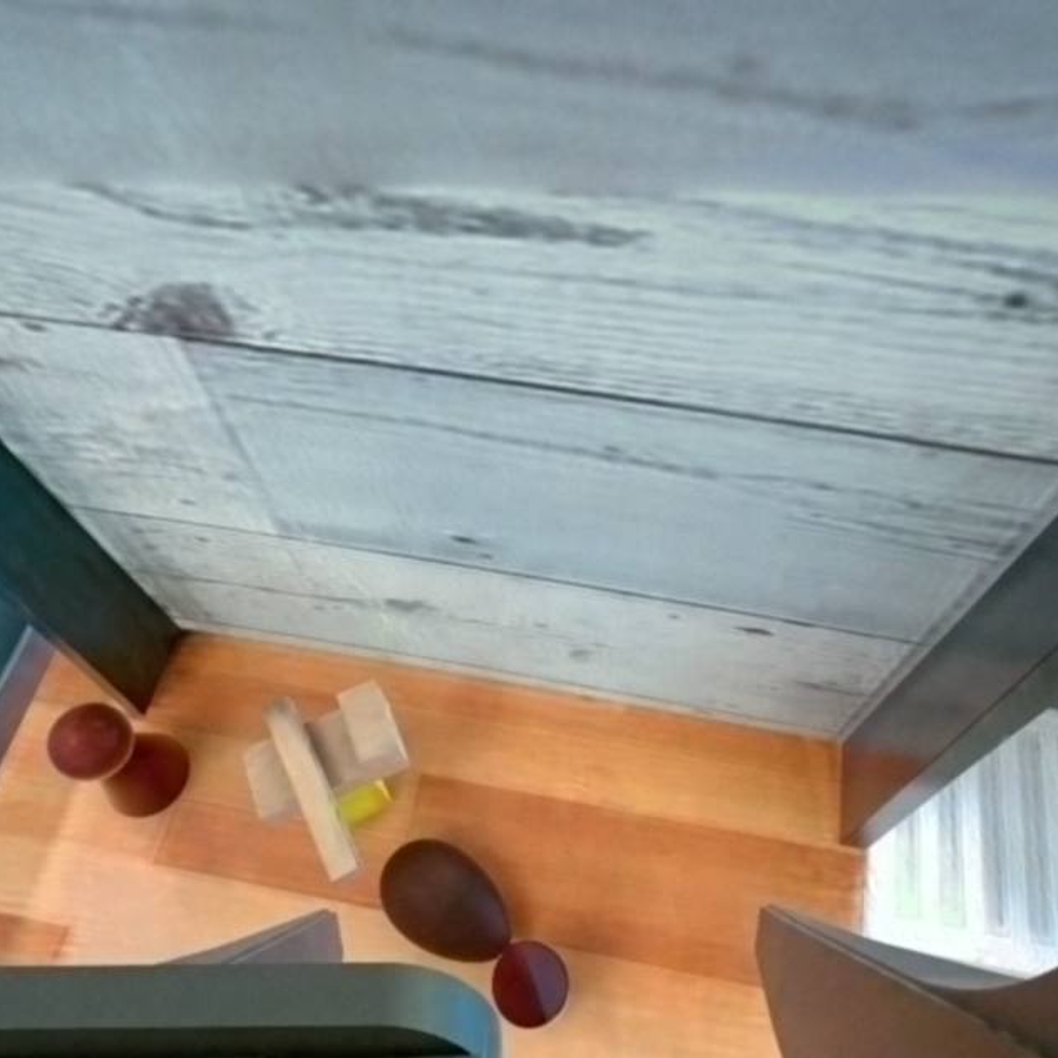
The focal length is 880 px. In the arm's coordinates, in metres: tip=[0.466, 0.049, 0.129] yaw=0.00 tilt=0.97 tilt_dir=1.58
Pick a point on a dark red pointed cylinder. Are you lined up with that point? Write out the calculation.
Dark red pointed cylinder: at (529, 993)
Where the gripper would land if it went straight down: (559, 975)
Error right in the picture ≈ -0.010 m
Error up in the picture ≈ -0.006 m
Picture right, in the arm's axes = (cos(yaw), sin(yaw)) = (cos(0.00), sin(0.00)) = (1.000, 0.000)
Picture up, in the arm's axes = (-sin(yaw), cos(yaw)) = (0.000, 1.000)
Move = error right · picture right + error up · picture up = -0.010 · (1.000, 0.000) + (-0.006) · (0.000, 1.000) = (-0.010, -0.006) m
Goal = tip + move = (0.466, 0.049) + (-0.010, -0.006) = (0.456, 0.043) m
Distance to move = √((-0.010)² + (-0.006)²) = 0.012 m
Lined up (within 0.02 m)? 0.012 < 0.02, so yes
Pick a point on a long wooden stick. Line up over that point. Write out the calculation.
Long wooden stick: at (298, 752)
Where the gripper would land if it went straight down: (559, 975)
Error right in the picture ≈ -0.095 m
Error up in the picture ≈ 0.073 m
Picture right, in the arm's axes = (cos(yaw), sin(yaw)) = (cos(0.00), sin(0.00)) = (1.000, 0.000)
Picture up, in the arm's axes = (-sin(yaw), cos(yaw)) = (0.000, 1.000)
Move = error right · picture right + error up · picture up = -0.095 · (1.000, 0.000) + 0.073 · (0.000, 1.000) = (-0.095, 0.073) m
Goal = tip + move = (0.466, 0.049) + (-0.095, 0.073) = (0.371, 0.122) m
Distance to move = √((-0.095)² + 0.073²) = 0.120 m
Already lined up (within 0.02 m)? 0.120 ≥ 0.02, so no
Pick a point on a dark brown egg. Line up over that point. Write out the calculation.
Dark brown egg: at (471, 923)
Where the gripper would land if it went straight down: (559, 975)
Error right in the picture ≈ -0.035 m
Error up in the picture ≈ 0.020 m
Picture right, in the arm's axes = (cos(yaw), sin(yaw)) = (cos(0.00), sin(0.00)) = (1.000, 0.000)
Picture up, in the arm's axes = (-sin(yaw), cos(yaw)) = (0.000, 1.000)
Move = error right · picture right + error up · picture up = -0.035 · (1.000, 0.000) + 0.020 · (0.000, 1.000) = (-0.035, 0.020) m
Goal = tip + move = (0.466, 0.049) + (-0.035, 0.020) = (0.431, 0.069) m
Distance to move = √((-0.035)² + 0.020²) = 0.040 m
Already lined up (within 0.02 m)? 0.040 ≥ 0.02, so no
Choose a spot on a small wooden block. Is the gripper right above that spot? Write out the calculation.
Small wooden block: at (359, 759)
Where the gripper would land if it went straight down: (559, 975)
Error right in the picture ≈ -0.072 m
Error up in the picture ≈ 0.069 m
Picture right, in the arm's axes = (cos(yaw), sin(yaw)) = (cos(0.00), sin(0.00)) = (1.000, 0.000)
Picture up, in the arm's axes = (-sin(yaw), cos(yaw)) = (0.000, 1.000)
Move = error right · picture right + error up · picture up = -0.072 · (1.000, 0.000) + 0.069 · (0.000, 1.000) = (-0.072, 0.069) m
Goal = tip + move = (0.466, 0.049) + (-0.072, 0.069) = (0.394, 0.118) m
Distance to move = √((-0.072)² + 0.069²) = 0.100 m
Lined up (within 0.02 m)? 0.100 ≥ 0.02, so no
